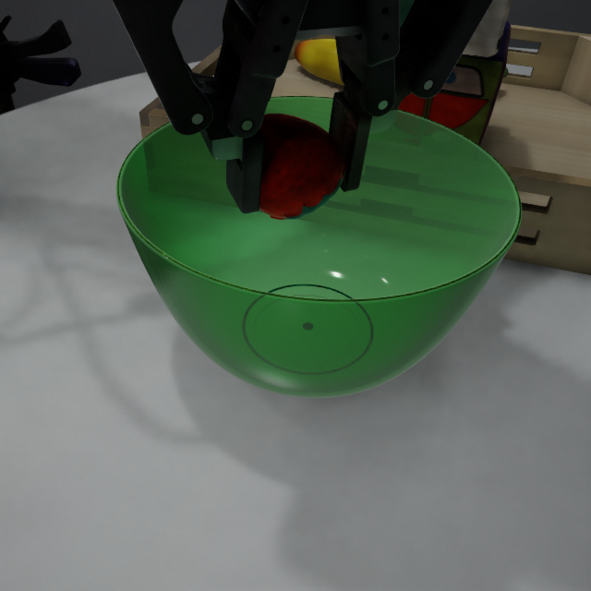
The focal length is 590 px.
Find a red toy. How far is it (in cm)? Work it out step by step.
Location: (309, 150)
Edge pixels: (302, 119), (302, 217)
Span in pixels = 217 - 119 = 98 px
Physical span ~ 3.8 cm
Depth = focal length * physical span / span in pixels = 590 * 3.8 / 98 = 22.9 cm
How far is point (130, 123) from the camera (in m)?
0.446
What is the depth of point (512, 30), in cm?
50.2
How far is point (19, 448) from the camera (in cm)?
22.5
